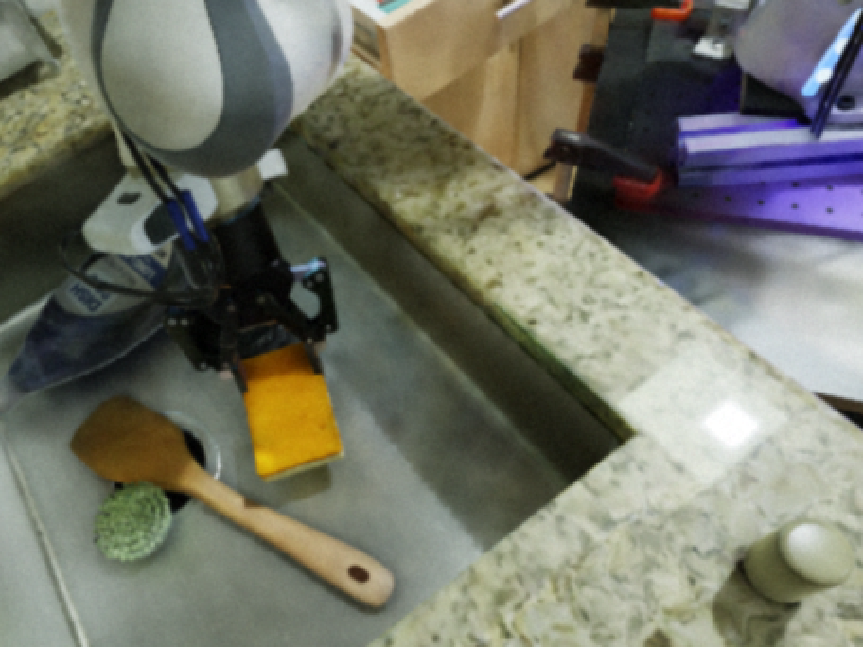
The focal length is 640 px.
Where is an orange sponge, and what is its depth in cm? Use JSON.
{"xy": [299, 419], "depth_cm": 52.9}
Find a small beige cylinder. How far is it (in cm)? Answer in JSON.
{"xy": [805, 559], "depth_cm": 27.3}
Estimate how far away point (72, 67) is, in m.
0.66
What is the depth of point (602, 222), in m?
0.58
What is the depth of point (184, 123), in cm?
29.6
